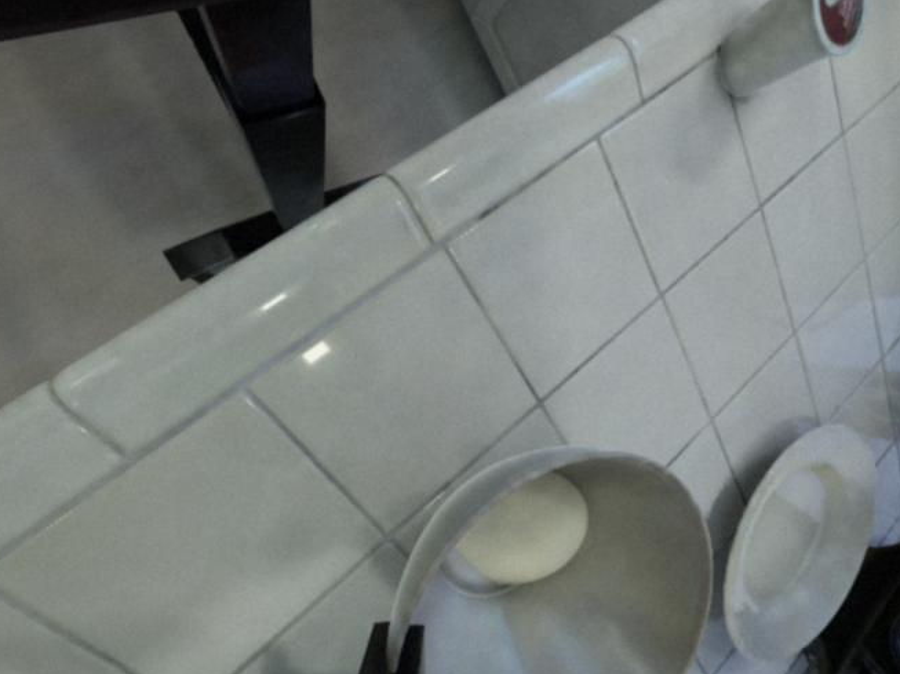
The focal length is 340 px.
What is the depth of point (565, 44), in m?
0.794
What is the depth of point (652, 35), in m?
0.187
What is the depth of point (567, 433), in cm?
20.7
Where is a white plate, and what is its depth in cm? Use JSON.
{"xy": [775, 619], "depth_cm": 29.4}
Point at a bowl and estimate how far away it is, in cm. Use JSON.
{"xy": [538, 667], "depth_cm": 14.7}
